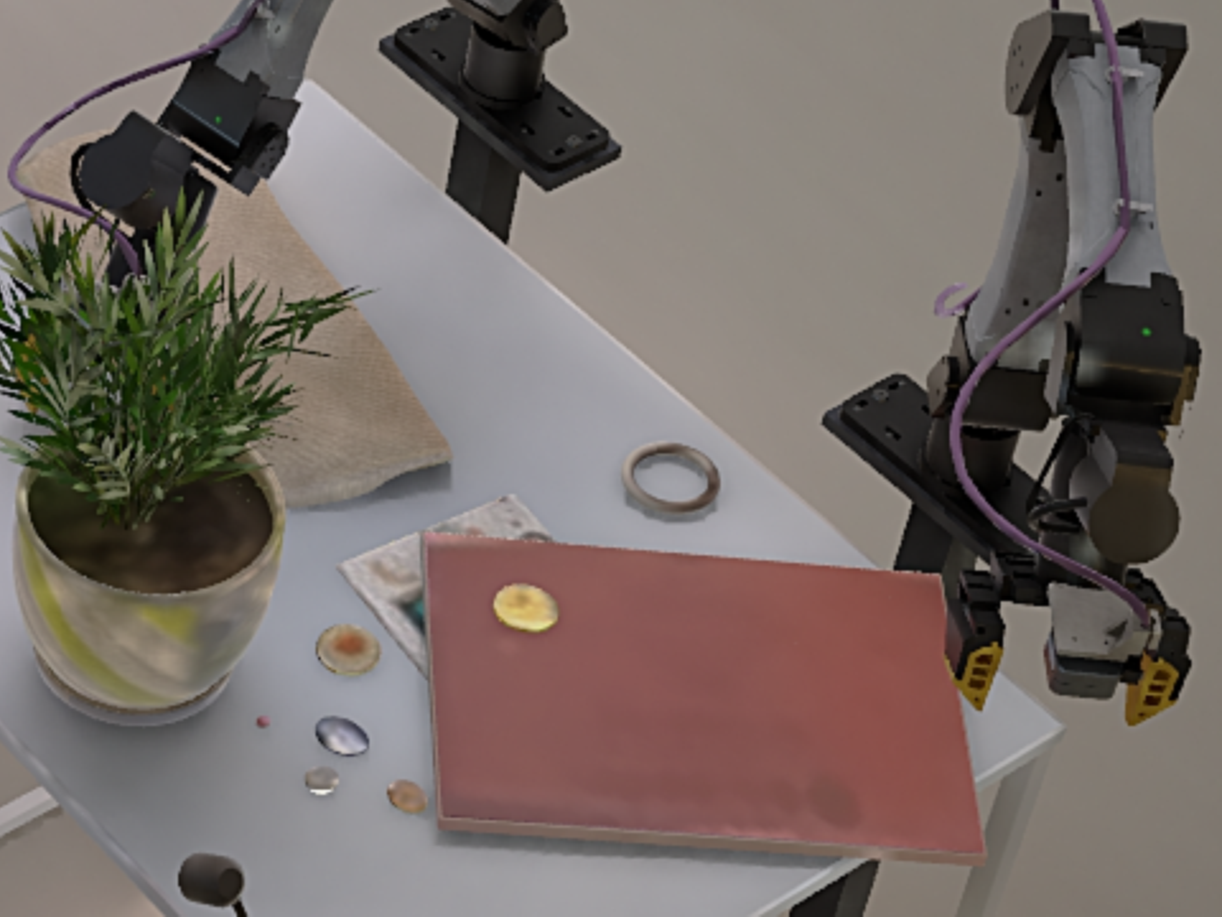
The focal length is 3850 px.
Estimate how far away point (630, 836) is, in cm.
255.9
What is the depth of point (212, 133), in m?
2.783
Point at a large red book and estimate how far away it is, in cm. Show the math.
Pixel: (703, 691)
Opposite edges: (427, 680), (964, 717)
Apparent size = sqrt((964 - 427)^2 + (717 - 680)^2) = 538 px
Real size: about 37.4 cm
Depth = focal length * real size / apparent size = 3850 * 37.4 / 538 = 267.6 cm
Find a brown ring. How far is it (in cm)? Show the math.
Pixel: (698, 500)
Opposite edges: (621, 477), (720, 477)
Apparent size = 720 - 621 = 99 px
Real size: about 7.4 cm
Depth = focal length * real size / apparent size = 3850 * 7.4 / 99 = 287.8 cm
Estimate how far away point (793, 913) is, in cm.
317.3
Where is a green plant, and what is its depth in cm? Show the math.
Pixel: (192, 520)
Opposite edges: (35, 647), (183, 205)
Apparent size = sqrt((183 - 35)^2 + (647 - 205)^2) = 466 px
Real size: about 31.1 cm
Depth = focal length * real size / apparent size = 3850 * 31.1 / 466 = 256.9 cm
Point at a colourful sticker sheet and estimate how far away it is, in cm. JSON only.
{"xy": [393, 589], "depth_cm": 271.8}
